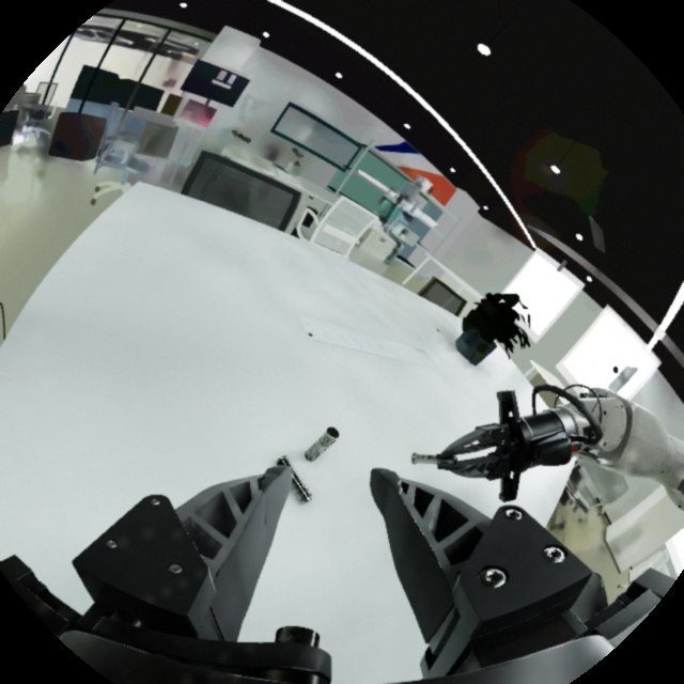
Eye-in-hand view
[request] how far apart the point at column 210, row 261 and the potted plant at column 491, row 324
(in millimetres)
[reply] 932 millimetres
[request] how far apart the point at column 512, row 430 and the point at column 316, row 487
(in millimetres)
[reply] 251 millimetres
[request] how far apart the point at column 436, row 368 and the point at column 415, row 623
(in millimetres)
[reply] 686 millimetres
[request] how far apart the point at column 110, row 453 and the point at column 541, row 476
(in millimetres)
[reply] 1068 millimetres
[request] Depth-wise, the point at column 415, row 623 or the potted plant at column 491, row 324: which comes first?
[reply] the point at column 415, row 623
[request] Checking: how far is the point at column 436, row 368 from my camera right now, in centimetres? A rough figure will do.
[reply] 81 centimetres
